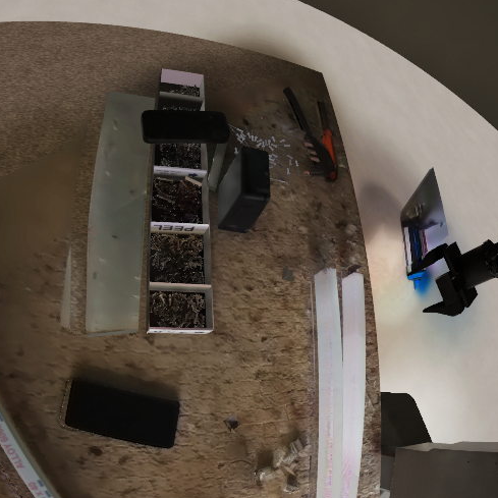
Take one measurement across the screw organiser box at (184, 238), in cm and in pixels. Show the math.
Real size ≈ 10.5 cm
Edges: (147, 238), (209, 238)
Size in pixels = 209 - 147 = 62 px
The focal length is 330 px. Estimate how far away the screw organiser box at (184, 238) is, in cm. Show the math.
Depth = focal length * real size / size in pixels = 330 * 10.5 / 62 = 55.9 cm
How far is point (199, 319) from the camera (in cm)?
53.4
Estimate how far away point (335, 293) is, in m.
0.580
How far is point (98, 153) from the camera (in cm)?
54.8
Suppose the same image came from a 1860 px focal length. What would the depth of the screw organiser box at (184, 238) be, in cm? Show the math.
Depth = focal length * real size / size in pixels = 1860 * 10.5 / 62 = 315.0 cm
